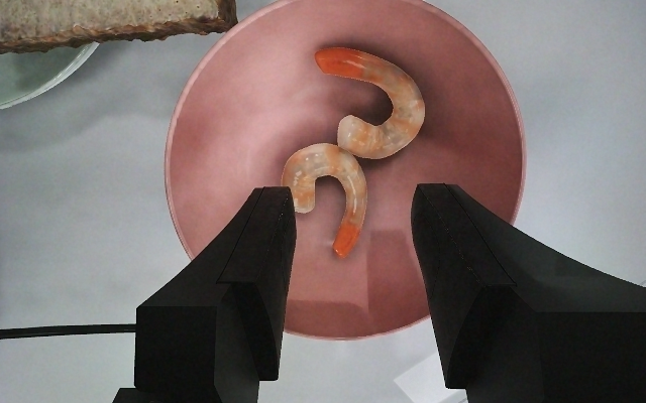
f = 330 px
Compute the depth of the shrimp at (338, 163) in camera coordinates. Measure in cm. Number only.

15.6

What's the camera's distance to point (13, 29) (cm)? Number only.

12.3

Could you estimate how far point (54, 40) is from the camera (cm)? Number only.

12.3

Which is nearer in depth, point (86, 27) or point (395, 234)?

point (86, 27)

